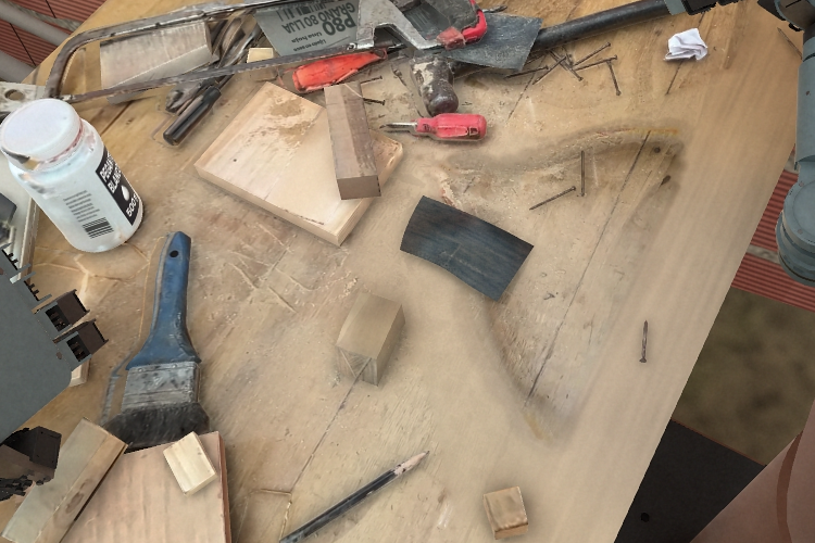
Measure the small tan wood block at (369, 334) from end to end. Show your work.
Physical size ~ 6.9 cm
Opposite edges: (351, 376), (385, 298)
Size in pixels = sqrt((385 - 351)**2 + (376 - 298)**2) = 85 px
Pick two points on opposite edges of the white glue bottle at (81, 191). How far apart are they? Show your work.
Physical size ~ 7.3 cm
Opposite edges: (46, 214), (119, 167)
Size in pixels = sqrt((119 - 46)**2 + (214 - 167)**2) = 87 px
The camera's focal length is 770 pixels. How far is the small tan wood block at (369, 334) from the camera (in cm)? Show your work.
Distance from the camera = focal length * physical size / size in pixels = 770 * 6.9 / 85 = 62.5 cm
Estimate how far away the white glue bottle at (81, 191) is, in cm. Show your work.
Distance from the camera = focal length * physical size / size in pixels = 770 * 7.3 / 87 = 64.6 cm
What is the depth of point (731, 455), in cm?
102.7
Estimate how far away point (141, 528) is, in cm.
54.1
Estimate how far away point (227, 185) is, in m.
0.739
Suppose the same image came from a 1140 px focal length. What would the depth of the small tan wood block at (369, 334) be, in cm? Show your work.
Distance from the camera = focal length * physical size / size in pixels = 1140 * 6.9 / 85 = 92.5 cm
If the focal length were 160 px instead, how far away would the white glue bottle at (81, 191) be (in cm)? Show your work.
Distance from the camera = focal length * physical size / size in pixels = 160 * 7.3 / 87 = 13.4 cm
